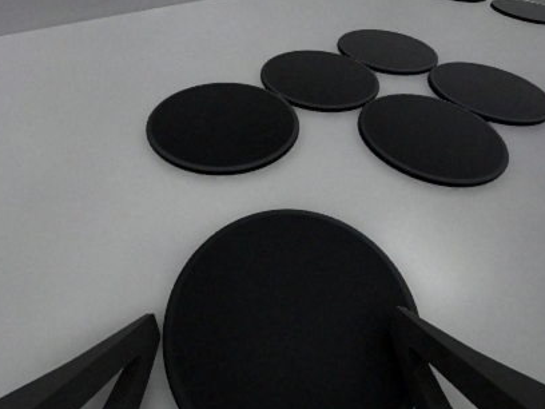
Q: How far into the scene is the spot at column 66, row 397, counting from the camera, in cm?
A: 6.0
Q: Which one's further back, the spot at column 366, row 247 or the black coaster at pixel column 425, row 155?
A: black coaster at pixel column 425, row 155
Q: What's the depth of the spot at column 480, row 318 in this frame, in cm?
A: 11.5
